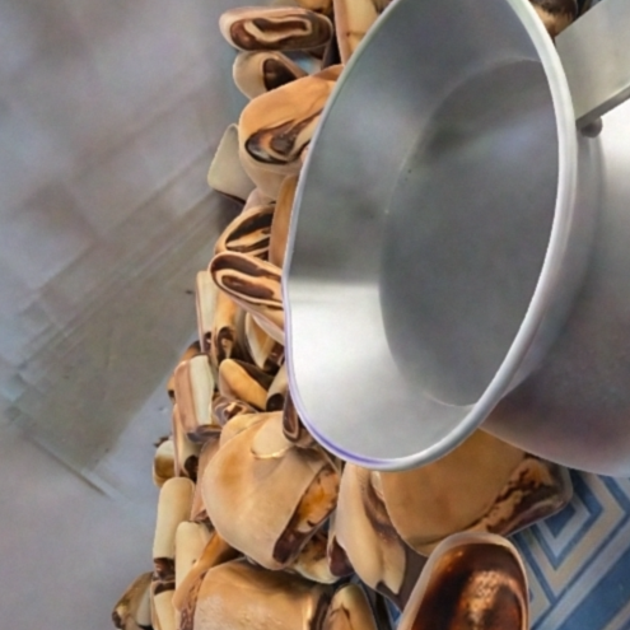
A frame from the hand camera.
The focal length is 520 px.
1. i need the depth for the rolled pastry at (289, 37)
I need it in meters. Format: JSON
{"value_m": 0.543}
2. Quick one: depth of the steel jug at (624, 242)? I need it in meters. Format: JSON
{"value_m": 0.120}
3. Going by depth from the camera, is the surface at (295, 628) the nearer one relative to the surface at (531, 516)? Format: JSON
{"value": false}
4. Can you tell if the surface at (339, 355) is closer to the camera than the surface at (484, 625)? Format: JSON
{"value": false}
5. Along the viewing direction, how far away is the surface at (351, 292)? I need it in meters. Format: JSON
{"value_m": 0.228}
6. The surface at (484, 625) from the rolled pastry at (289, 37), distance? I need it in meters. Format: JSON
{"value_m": 0.544}
